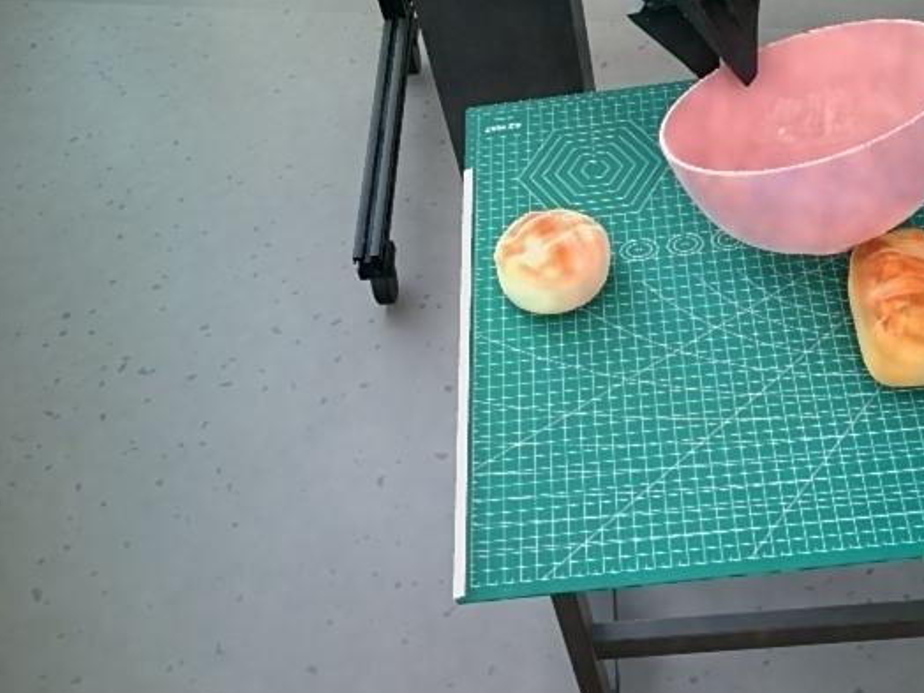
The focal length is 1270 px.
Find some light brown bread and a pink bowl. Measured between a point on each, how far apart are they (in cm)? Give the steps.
Light brown bread: pixel (533, 267), depth ≈ 84.7 cm
Pink bowl: pixel (873, 101), depth ≈ 89.7 cm
Offset in the image plane ≈ 26.8 cm
Depth offset = 89.7 − 84.7 = 5.0 cm
Total distance = √(offset in the image plane² + depth offset²) = √(26.8² + 5.0²) = 27.3 cm
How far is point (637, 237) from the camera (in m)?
0.91
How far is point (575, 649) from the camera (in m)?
1.25
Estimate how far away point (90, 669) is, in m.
1.60
